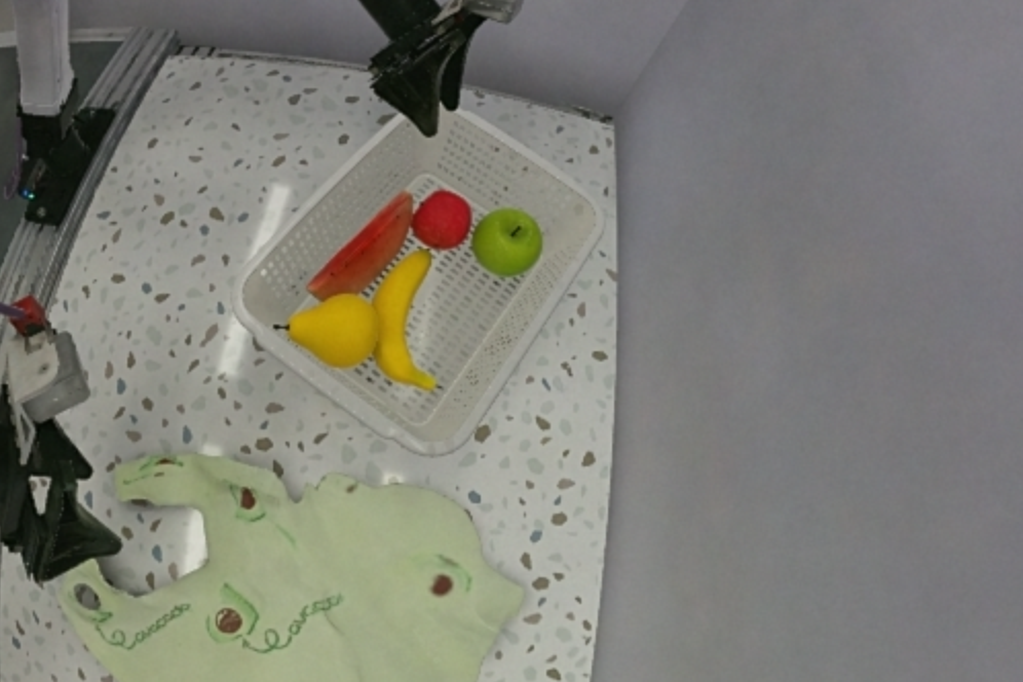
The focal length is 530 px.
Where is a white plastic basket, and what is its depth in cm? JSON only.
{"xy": [391, 422], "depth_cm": 44.6}
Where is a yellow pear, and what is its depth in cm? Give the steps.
Pixel: (350, 342)
Edge pixels: (318, 306), (346, 367)
Span in pixels = √((346 − 318)² + (367 − 306)²) = 67 px
Real span ≈ 6.5 cm
Distance = focal length × real span ÷ span in pixels = 530 × 6.5 ÷ 67 = 51.4 cm
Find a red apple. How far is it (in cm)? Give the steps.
Pixel: (434, 222)
Edge pixels: (429, 247), (455, 194)
Span in pixels = √((455 − 429)² + (247 − 194)²) = 59 px
Real span ≈ 6.6 cm
Distance = focal length × real span ÷ span in pixels = 530 × 6.6 ÷ 59 = 59.3 cm
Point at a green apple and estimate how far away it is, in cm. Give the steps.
Pixel: (514, 241)
Edge pixels: (470, 242), (541, 242)
Span in pixels = 541 − 470 = 71 px
Real span ≈ 7.8 cm
Distance = focal length × real span ÷ span in pixels = 530 × 7.8 ÷ 71 = 58.2 cm
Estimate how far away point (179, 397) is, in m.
0.51
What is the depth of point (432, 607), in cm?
50.0
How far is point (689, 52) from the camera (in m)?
0.56
